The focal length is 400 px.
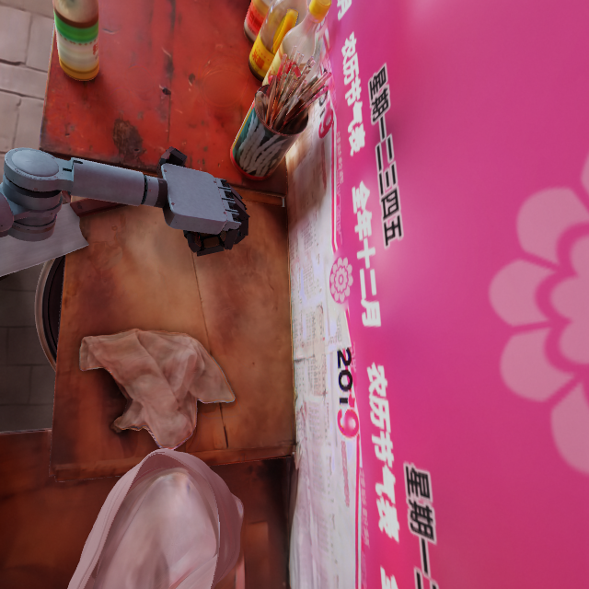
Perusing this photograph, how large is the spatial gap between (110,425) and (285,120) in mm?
583

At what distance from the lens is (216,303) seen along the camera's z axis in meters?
0.743

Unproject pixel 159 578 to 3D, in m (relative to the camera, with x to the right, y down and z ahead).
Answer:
(-0.158, 0.334, 0.472)

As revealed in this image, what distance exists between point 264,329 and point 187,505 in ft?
1.112

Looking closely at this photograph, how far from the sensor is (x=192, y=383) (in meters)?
0.675

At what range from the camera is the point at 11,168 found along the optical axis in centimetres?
46.7

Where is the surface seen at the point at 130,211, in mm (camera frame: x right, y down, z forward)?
(-294, -149, 720)

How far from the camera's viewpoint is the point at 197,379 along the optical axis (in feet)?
2.235

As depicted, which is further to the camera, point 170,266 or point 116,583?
point 170,266

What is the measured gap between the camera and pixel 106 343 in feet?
2.084

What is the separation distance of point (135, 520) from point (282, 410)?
312 millimetres

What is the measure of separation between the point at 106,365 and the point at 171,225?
24.4cm

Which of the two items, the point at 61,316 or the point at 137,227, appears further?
the point at 137,227

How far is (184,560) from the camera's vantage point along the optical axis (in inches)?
19.16

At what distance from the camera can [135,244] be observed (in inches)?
27.96

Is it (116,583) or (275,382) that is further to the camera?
(275,382)

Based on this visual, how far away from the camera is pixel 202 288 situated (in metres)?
0.740
